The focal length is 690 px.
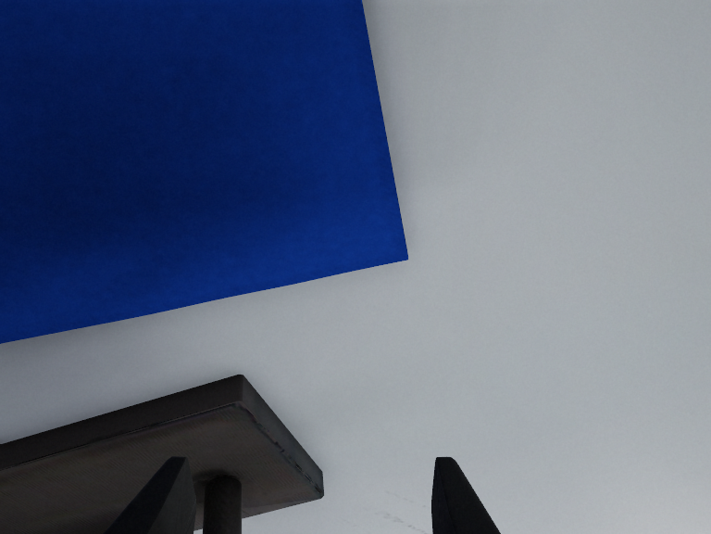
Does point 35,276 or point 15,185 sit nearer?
point 15,185

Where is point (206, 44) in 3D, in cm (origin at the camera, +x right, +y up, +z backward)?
(-3.4, 5.0, -15.5)

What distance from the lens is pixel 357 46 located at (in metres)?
0.16

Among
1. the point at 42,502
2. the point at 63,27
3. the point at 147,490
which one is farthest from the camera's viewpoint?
the point at 42,502

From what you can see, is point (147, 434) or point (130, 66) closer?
point (130, 66)

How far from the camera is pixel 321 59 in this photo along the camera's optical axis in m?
0.16

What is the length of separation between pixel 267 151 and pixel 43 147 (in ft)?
0.18

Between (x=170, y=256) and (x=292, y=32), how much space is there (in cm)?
7.8

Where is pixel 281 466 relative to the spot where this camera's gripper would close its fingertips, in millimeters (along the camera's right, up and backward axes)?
(-22, -43, -154)

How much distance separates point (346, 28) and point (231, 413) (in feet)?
0.49

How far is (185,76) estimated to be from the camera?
16.0 cm

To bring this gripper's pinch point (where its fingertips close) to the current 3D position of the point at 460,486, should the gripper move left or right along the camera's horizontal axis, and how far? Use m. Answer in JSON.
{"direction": "right", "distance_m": 0.025}

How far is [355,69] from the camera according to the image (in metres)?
0.16

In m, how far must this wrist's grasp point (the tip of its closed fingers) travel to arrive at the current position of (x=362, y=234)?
0.09

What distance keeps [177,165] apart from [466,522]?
118 millimetres

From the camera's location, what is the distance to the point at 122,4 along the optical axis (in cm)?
14.7

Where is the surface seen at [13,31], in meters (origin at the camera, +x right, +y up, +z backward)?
(-0.074, 0.051, -0.149)

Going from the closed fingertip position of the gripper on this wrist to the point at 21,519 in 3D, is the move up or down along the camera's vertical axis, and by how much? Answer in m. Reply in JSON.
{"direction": "down", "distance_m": 0.068}

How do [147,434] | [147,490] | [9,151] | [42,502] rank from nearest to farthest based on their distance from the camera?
1. [147,490]
2. [9,151]
3. [147,434]
4. [42,502]

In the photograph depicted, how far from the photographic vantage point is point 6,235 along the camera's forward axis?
189mm

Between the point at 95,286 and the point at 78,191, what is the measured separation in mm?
36

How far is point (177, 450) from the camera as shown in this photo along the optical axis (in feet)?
0.86

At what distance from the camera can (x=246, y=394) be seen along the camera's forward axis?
25.0cm

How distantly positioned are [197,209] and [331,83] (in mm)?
53

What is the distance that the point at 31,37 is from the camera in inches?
5.92

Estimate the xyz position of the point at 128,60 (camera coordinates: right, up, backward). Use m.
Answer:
(-0.052, 0.047, -0.156)
